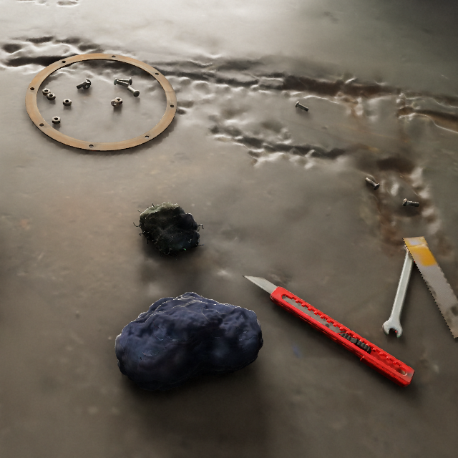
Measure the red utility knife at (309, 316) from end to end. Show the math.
Physical span: about 13.3 cm
Edges: (246, 276), (411, 380)
Apparent span = sqrt((411 - 246)^2 + (380 - 276)^2) = 195 px
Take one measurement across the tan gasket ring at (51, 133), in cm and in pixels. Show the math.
Physical span: about 13.9 cm
Edges: (25, 102), (176, 102)
Apparent span = 176 - 25 = 151 px
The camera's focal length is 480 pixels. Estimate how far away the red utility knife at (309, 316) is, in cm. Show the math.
Distance = focal length * physical span / apparent span = 480 * 13.3 / 195 = 32.7 cm
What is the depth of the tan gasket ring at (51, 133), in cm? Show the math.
Distance = focal length * physical span / apparent span = 480 * 13.9 / 151 = 44.2 cm
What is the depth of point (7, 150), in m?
0.407
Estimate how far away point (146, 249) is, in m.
0.370
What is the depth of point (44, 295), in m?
0.333
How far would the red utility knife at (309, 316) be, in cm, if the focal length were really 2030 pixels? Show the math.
Distance = focal length * physical span / apparent span = 2030 * 13.3 / 195 = 138.5 cm
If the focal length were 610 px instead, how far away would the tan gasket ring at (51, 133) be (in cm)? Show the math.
Distance = focal length * physical span / apparent span = 610 * 13.9 / 151 = 56.2 cm
